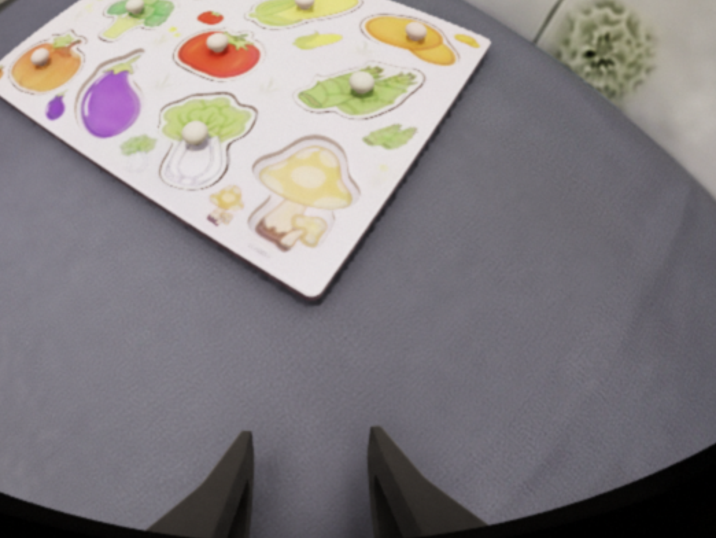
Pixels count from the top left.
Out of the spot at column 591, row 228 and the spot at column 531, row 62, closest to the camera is the spot at column 591, row 228.
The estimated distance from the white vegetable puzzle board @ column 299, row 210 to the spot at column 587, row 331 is 15 centimetres.
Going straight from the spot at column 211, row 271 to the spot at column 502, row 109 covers 20 centimetres.
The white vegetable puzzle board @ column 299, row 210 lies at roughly 21 centimetres from the camera.
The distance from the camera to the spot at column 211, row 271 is 20 centimetres.
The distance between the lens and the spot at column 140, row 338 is 18 centimetres.
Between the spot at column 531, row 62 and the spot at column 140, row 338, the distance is 31 centimetres.
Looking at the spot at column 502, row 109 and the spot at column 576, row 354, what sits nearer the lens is the spot at column 576, row 354.
